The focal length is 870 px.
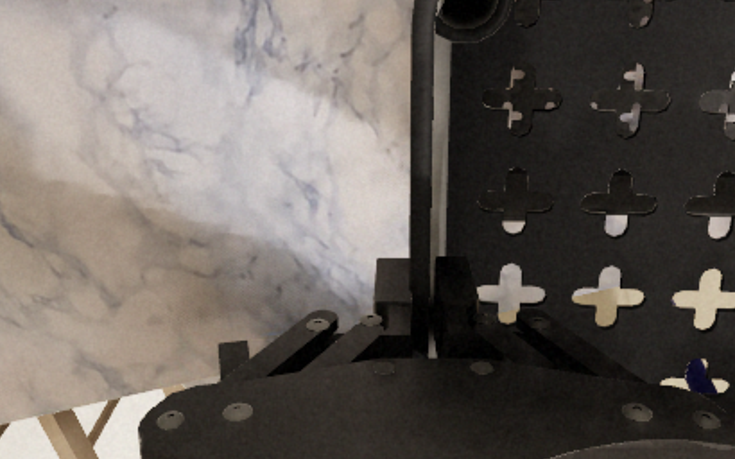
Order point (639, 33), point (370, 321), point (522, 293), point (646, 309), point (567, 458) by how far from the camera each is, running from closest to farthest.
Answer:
point (567, 458) → point (370, 321) → point (639, 33) → point (646, 309) → point (522, 293)

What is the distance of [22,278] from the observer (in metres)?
0.69

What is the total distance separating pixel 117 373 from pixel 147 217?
5.81 inches

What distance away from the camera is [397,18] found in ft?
1.89

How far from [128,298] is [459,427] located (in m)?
0.60

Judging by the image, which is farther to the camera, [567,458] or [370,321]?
[370,321]

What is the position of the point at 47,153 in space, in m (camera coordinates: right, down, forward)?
(-0.236, -0.057, 0.640)

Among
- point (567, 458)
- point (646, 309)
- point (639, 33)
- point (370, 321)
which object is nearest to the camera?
point (567, 458)

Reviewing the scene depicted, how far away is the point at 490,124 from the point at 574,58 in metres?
0.03

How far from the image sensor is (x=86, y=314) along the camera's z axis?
2.293ft

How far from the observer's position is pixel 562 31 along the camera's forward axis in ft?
0.66

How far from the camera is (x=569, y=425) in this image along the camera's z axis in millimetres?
129

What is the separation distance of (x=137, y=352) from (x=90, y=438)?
528 millimetres

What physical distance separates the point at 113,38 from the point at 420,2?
0.49 metres

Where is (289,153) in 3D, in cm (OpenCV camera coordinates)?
(-5.6, -5.6, 62.5)

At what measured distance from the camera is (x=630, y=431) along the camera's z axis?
12.7 centimetres

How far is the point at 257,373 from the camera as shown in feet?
0.49

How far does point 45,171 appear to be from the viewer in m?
0.65

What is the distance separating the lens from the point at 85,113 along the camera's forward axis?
2.047ft

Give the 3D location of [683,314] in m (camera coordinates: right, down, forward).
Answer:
(0.085, 0.023, 0.233)

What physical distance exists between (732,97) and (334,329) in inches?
17.26

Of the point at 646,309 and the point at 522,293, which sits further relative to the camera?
the point at 522,293

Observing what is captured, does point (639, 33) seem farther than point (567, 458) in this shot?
Yes
